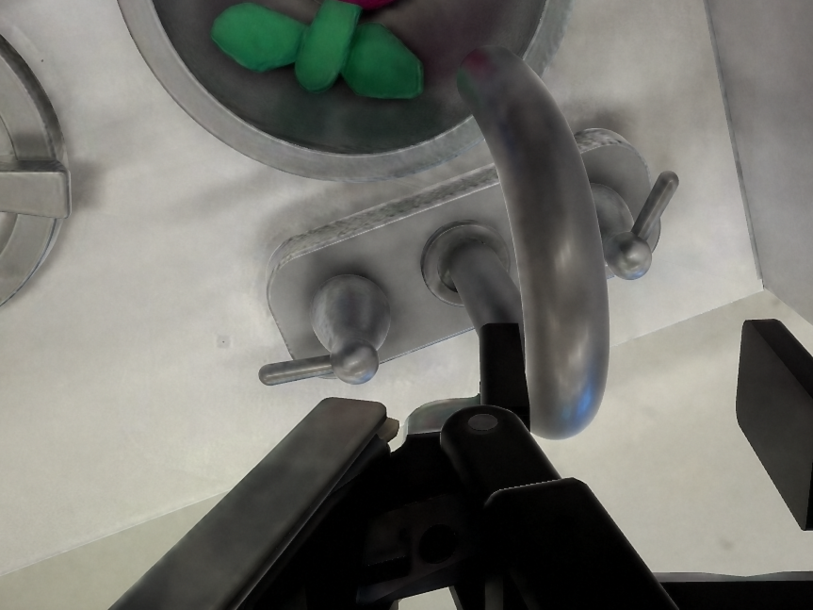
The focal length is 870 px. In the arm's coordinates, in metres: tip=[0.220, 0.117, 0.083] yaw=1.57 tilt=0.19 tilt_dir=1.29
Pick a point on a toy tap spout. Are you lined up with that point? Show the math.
Toy tap spout: pixel (558, 200)
Where the gripper would land: (594, 319)
Offset right in the picture ≈ -0.007 m
Offset up in the picture ≈ 0.025 m
Picture right, in the arm's axes = (cos(yaw), sin(yaw)) = (cos(1.57), sin(1.57)) = (0.001, 1.000)
Picture up, in the arm's axes = (-sin(yaw), cos(yaw)) = (-1.000, 0.001)
Move = offset right * picture right + offset up * picture up = -0.007 * (0.001, 1.000) + 0.025 * (-1.000, 0.001) = (-0.025, -0.007) m
Goal = tip + move = (0.220, 0.117) + (-0.025, -0.007) = (0.195, 0.110) m
Length of the move = sqrt((-0.025)^2 + (-0.007)^2) = 0.026 m
Lined up (within 0.02 m)? 0.026 >= 0.02, so no
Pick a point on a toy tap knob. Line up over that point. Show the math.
Toy tap knob: pixel (618, 242)
Where the gripper would land: (594, 319)
Offset right in the picture ≈ 0.042 m
Offset up in the picture ≈ -0.022 m (as if seen from straight overhead; perspective puts the point's pixel above the landing spot)
Picture right, in the arm's axes = (cos(yaw), sin(yaw)) = (cos(1.57), sin(1.57)) = (0.001, 1.000)
Picture up, in the arm's axes = (-sin(yaw), cos(yaw)) = (-1.000, 0.001)
Move = offset right * picture right + offset up * picture up = 0.042 * (0.001, 1.000) + (-0.022) * (-1.000, 0.001) = (0.022, 0.042) m
Goal = tip + move = (0.220, 0.117) + (0.022, 0.042) = (0.242, 0.159) m
Length of the move = sqrt(0.022^2 + 0.042^2) = 0.047 m
Lined up already (within 0.02 m)? 0.047 >= 0.02, so no
